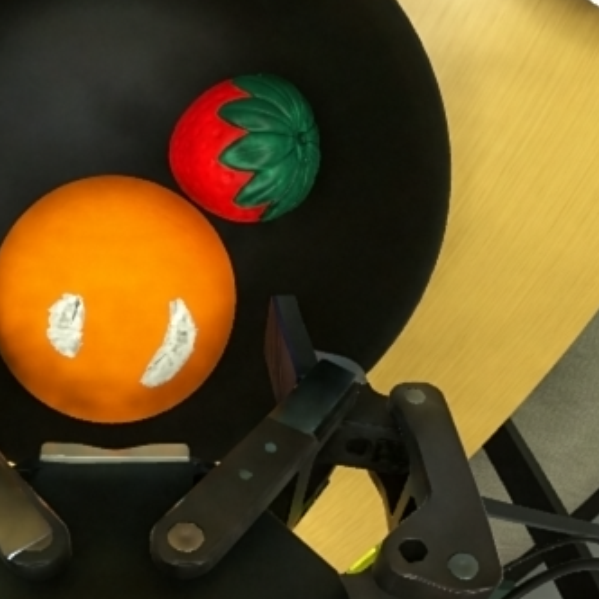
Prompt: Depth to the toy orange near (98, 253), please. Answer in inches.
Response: 5.9

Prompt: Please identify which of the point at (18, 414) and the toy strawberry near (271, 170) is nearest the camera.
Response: toy strawberry near (271, 170)

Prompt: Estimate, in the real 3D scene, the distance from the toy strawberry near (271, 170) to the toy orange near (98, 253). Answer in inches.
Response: 1.9

